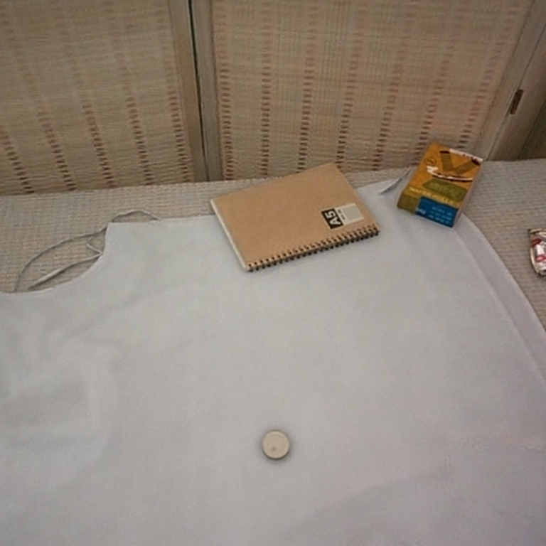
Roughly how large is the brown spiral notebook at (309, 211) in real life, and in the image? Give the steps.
True size ≈ 21.2 cm
Edge pixels: (227, 236), (359, 197)
Apparent size = √((359 − 227)² + (236 − 197)²) = 138 px
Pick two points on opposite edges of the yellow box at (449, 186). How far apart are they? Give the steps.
True size ≈ 8.8 cm
Edge pixels: (415, 173), (469, 195)
Apparent size = √((469 − 415)² + (195 − 173)²) = 58 px
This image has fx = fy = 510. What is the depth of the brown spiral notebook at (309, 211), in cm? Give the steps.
Depth = focal length × true size / apparent size = 510 × 21.2 / 138 = 78.3 cm
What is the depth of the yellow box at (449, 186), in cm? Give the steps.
Depth = focal length × true size / apparent size = 510 × 8.8 / 58 = 77.4 cm
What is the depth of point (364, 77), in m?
0.766
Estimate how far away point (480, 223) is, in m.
0.757
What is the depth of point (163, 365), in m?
0.601
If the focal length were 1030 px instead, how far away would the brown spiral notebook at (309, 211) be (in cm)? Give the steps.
Depth = focal length × true size / apparent size = 1030 × 21.2 / 138 = 158.2 cm
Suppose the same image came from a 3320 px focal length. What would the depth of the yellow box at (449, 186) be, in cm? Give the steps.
Depth = focal length × true size / apparent size = 3320 × 8.8 / 58 = 503.7 cm
